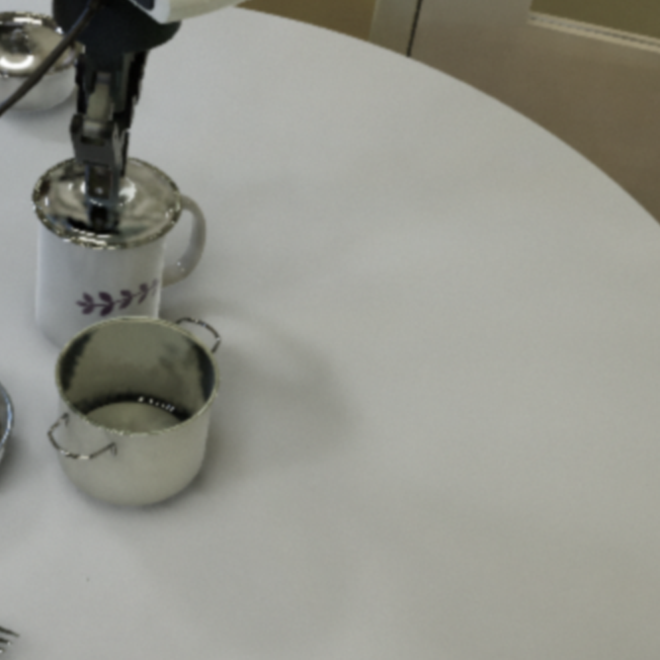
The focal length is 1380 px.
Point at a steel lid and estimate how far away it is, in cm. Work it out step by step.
Position in the image: (60, 212)
Edges: (31, 202), (181, 202)
Size in pixels = 181 - 31 = 150 px
Real size ≈ 9.5 cm
Distance = focal length * real size / size in pixels = 1380 * 9.5 / 150 = 87.4 cm
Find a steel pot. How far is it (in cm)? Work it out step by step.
Position in the image: (139, 376)
Edges: (122, 505), (144, 316)
Size in pixels = sqrt((144 - 122)^2 + (505 - 316)^2) = 190 px
Real size ≈ 11.3 cm
Distance = focal length * real size / size in pixels = 1380 * 11.3 / 190 = 82.1 cm
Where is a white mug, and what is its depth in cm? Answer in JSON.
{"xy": [95, 281], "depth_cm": 86.8}
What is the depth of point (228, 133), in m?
1.14
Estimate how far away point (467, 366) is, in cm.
95.8
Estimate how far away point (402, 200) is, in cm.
109.9
